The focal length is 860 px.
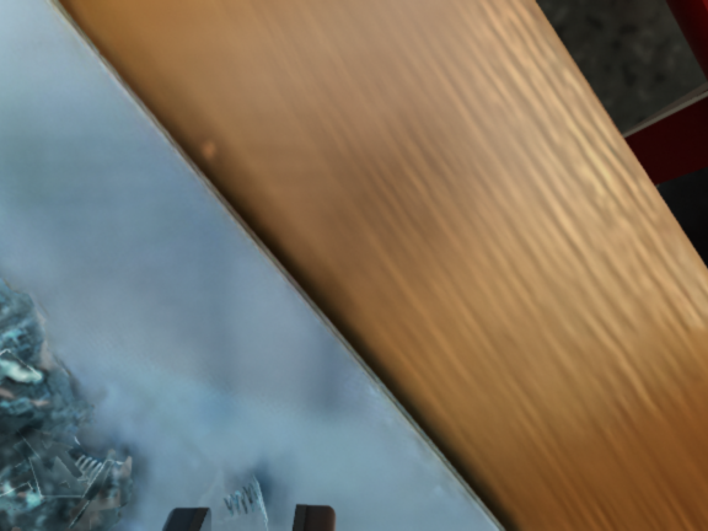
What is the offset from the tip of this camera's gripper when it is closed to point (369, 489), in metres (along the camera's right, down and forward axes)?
(0.022, -0.003, 0.036)

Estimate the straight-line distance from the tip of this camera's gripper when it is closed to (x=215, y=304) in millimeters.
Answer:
55

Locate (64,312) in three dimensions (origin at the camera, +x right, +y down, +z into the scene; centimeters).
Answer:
(-6.2, 1.0, 18.6)

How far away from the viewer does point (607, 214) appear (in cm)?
19.5

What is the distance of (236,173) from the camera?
192 mm

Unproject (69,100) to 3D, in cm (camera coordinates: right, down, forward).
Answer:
(-5.9, -3.5, 18.1)

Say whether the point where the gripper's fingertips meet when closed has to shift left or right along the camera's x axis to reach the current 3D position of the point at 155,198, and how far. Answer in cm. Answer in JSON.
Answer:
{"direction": "left", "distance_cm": 2.4}

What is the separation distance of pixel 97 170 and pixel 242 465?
72 millimetres

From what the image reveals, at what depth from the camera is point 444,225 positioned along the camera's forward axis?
0.195 m

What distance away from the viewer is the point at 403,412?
19.3 cm

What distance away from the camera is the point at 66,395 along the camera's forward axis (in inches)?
7.29

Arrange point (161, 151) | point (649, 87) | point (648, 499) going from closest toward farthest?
point (161, 151) < point (648, 499) < point (649, 87)

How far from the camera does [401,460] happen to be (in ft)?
0.633

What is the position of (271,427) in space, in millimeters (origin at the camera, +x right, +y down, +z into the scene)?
(-18, 36, 191)

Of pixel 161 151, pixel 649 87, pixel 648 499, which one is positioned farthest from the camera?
pixel 649 87

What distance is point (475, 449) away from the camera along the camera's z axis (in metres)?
0.202

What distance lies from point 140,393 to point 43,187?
0.049m

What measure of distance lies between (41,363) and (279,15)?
0.299ft

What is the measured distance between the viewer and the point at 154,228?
0.606ft

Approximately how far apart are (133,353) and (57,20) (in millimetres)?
72

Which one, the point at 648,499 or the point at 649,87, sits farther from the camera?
the point at 649,87

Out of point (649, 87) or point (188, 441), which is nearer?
point (188, 441)

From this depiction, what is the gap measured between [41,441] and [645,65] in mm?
859

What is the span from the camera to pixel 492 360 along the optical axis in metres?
0.199

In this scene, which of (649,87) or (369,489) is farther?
(649,87)
